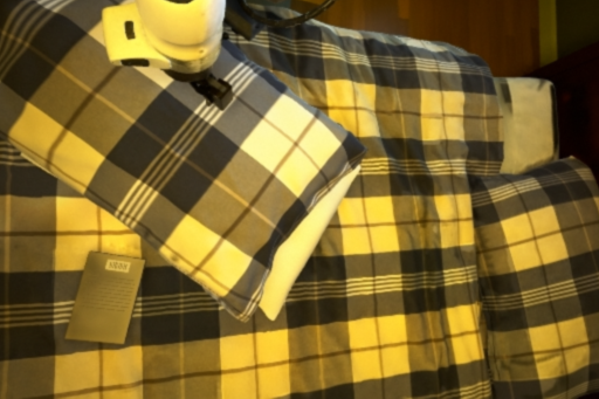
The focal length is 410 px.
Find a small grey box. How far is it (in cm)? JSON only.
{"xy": [110, 298], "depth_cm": 83.5}
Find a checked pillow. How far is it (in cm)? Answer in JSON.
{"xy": [548, 332], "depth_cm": 113.5}
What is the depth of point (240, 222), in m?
0.762
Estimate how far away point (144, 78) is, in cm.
70.1
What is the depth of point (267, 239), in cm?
80.1
